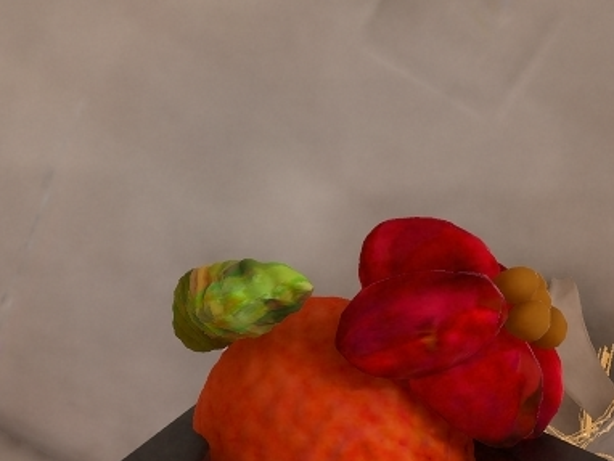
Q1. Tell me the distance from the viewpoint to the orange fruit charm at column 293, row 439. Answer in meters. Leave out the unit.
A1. 0.076

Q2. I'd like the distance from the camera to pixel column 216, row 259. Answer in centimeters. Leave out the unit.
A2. 15.5

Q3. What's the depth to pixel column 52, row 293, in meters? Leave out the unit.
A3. 0.159

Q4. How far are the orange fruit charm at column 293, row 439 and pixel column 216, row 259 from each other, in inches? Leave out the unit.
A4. 3.2

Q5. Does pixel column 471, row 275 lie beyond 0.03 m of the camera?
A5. yes

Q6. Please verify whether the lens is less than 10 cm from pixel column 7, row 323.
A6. no

